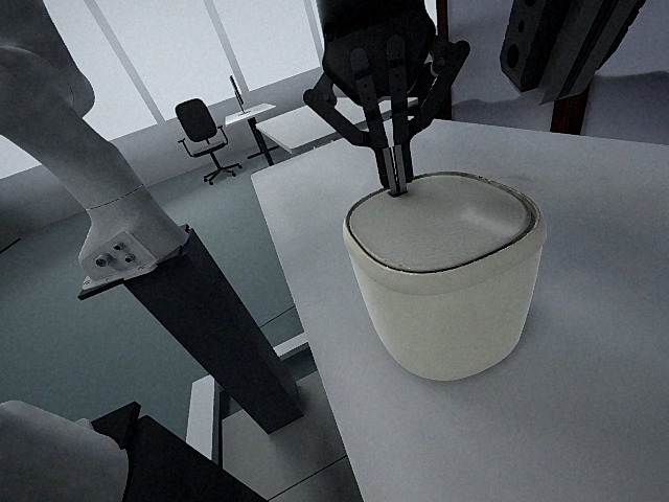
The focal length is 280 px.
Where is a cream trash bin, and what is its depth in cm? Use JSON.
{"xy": [461, 303], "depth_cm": 16.8}
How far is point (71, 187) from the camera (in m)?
0.493
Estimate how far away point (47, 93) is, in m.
0.409
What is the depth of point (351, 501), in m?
0.781
